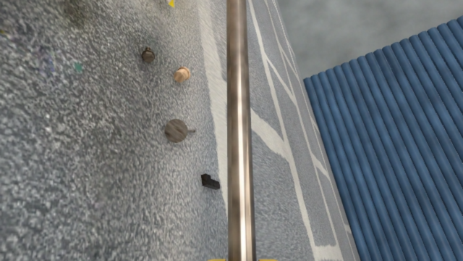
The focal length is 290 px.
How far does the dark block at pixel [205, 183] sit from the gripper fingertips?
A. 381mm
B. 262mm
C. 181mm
A.
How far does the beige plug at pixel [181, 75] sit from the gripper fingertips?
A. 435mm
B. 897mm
A.
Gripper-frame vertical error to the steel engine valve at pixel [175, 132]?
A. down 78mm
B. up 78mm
A.
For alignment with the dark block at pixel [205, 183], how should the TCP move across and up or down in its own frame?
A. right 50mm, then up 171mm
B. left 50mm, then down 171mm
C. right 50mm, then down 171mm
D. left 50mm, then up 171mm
B.
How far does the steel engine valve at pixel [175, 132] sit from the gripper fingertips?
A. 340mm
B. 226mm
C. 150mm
A.
